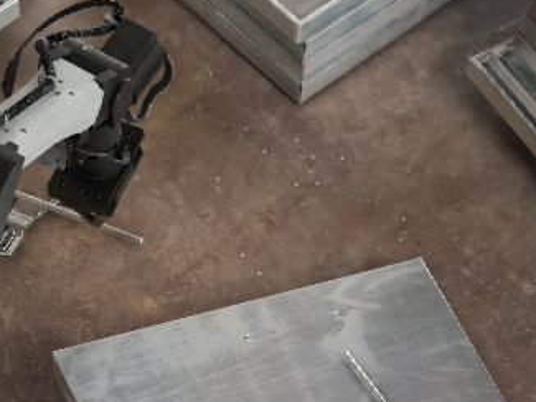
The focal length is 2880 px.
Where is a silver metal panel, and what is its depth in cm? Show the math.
Location: (243, 401)
Opposite edges: (56, 380), (492, 380)
Apparent size = 492 - 56 = 436 px
Real size ≈ 45.1 cm
Distance from the camera = focal length * real size / apparent size = 2880 * 45.1 / 436 = 297.9 cm
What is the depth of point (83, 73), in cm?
270.6
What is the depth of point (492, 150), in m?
3.142
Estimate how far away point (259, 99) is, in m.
3.171
